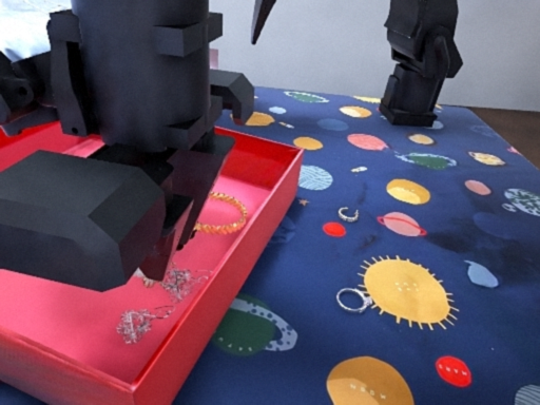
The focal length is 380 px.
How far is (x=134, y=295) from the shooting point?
246 mm

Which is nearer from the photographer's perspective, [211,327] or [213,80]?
[211,327]

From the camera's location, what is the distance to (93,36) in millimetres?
151

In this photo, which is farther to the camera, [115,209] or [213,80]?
[213,80]

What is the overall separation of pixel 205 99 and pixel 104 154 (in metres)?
0.052

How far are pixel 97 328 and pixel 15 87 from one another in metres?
0.137

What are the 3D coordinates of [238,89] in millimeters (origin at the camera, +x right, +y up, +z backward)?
(-20, 73, -247)

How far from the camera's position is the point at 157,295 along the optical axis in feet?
0.815

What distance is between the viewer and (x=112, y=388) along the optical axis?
0.499 feet

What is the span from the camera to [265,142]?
0.346 meters

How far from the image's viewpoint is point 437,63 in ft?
1.590

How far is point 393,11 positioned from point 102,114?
1.486ft

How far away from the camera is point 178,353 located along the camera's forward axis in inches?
7.25

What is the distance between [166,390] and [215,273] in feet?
0.195

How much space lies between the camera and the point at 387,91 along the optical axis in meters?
0.550

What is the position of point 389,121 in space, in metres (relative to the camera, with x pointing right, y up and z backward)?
(0.172, 0.116, -0.552)

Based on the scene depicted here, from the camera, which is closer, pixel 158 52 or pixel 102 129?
pixel 158 52

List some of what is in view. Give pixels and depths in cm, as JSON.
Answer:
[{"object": "silver filigree earring", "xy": [130, 314], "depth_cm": 23.0}, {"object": "silver ring", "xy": [362, 308], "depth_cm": 25.6}, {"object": "gold bangle", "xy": [212, 230], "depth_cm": 29.2}]
